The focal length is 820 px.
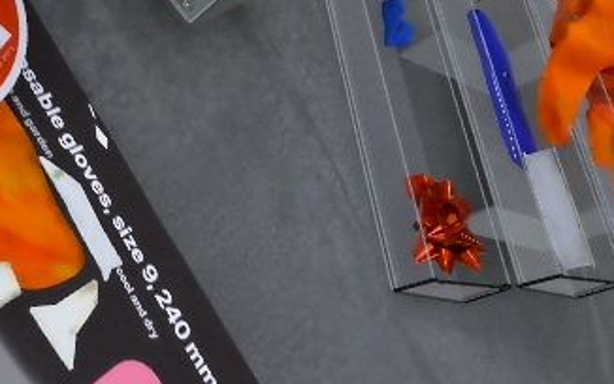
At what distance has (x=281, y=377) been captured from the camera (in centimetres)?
41.7

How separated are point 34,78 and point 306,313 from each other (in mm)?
213

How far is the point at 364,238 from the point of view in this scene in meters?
0.514

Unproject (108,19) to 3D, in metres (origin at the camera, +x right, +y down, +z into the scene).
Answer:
(-0.104, -0.090, 0.415)

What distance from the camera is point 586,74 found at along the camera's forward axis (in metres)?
0.612

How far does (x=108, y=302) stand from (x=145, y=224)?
0.039 meters

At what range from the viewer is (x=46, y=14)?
39.0 cm

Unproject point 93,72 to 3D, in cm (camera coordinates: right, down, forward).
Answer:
(-10.7, -6.0, 39.9)

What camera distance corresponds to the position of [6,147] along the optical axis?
0.923 ft

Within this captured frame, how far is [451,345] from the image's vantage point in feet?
1.771

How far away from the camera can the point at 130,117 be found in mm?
404

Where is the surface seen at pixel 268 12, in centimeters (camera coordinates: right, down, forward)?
(-2.6, -11.8, 53.5)

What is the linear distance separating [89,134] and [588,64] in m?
0.416

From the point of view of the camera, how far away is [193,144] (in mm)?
436

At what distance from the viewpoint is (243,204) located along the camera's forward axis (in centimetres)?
44.4

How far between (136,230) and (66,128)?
0.047 meters
